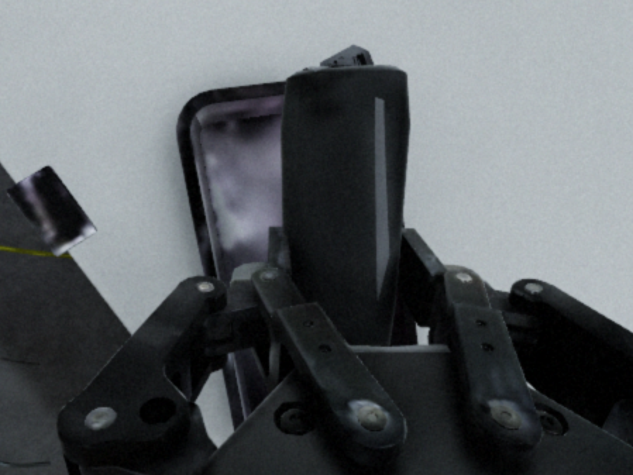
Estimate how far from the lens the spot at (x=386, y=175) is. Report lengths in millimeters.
145
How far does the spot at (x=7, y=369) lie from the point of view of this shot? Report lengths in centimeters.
89.3
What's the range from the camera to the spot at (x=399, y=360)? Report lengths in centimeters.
9.9
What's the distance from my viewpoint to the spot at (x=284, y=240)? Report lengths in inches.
6.0
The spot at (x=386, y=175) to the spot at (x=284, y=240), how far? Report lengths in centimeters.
4.2
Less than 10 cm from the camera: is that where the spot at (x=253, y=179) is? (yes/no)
no
